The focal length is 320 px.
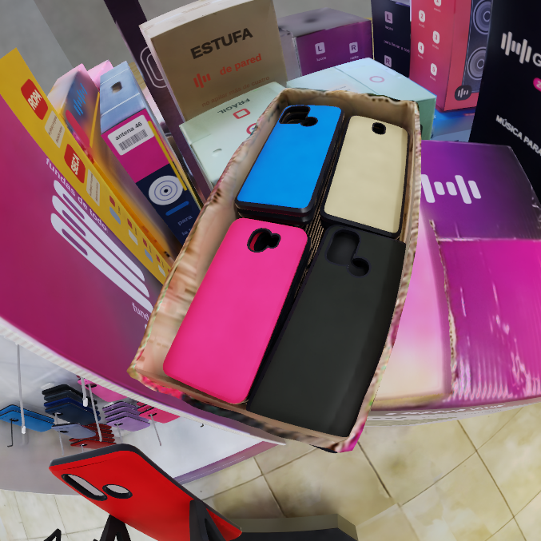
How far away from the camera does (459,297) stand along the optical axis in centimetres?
31.5

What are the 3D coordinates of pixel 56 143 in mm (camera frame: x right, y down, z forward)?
(-402, -241, 467)

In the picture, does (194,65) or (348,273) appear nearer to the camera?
(348,273)

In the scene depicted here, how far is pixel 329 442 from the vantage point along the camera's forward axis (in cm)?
15.2

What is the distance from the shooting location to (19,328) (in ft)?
0.603

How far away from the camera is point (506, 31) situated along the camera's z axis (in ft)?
1.238

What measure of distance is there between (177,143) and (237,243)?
4.176ft

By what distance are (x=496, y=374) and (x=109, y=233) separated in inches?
23.55

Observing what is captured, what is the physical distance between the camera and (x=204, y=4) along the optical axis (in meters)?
0.736

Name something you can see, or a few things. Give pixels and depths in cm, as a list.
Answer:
- red phone case (124, 468): 14.7 cm
- pink phone case (228, 299): 24.7 cm

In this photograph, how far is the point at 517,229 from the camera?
34.0cm

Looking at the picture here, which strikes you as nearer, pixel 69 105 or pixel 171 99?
pixel 69 105

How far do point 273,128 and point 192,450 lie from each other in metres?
1.015

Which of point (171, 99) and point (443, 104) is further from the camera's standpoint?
point (171, 99)

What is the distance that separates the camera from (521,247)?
32.6 centimetres

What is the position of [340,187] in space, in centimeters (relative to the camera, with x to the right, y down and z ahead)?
(6.5, -7.7, 28.3)

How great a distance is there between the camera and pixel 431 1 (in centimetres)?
61.7

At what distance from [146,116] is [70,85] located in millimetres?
297
